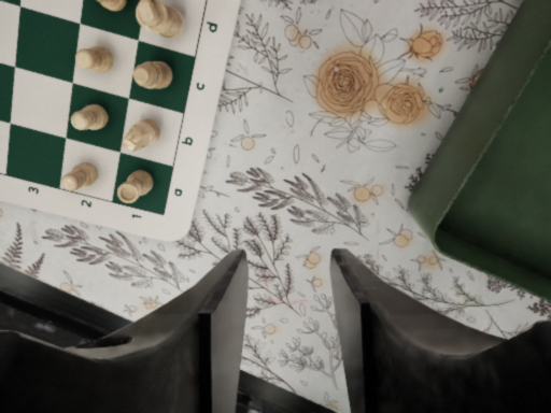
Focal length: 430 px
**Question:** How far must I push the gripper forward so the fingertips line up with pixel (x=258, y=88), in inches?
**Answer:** About 6.4 inches along the axis.

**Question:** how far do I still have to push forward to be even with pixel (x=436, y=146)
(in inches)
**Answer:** Something like 5.6 inches.

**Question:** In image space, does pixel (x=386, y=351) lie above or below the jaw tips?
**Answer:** In the photo, pixel (x=386, y=351) is below the jaw tips.

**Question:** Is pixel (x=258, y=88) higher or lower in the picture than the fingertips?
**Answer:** In the picture, pixel (x=258, y=88) appears higher than the fingertips.

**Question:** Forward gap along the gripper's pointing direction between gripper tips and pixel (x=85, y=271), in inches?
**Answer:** I'd say 3.6 inches.

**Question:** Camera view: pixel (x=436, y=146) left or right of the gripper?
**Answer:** Right, no doubt.

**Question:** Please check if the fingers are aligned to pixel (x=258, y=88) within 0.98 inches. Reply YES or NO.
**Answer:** NO

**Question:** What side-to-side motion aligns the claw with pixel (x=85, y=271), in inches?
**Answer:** I'd say 5.8 inches to the left.

